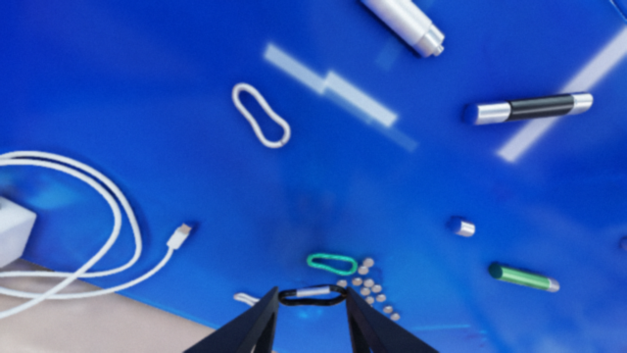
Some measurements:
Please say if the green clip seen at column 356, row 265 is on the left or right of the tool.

Right.

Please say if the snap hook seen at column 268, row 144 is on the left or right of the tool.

Left.

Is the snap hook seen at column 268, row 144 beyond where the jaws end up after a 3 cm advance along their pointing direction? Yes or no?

No.

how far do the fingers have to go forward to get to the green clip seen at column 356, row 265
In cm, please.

3.8 cm.

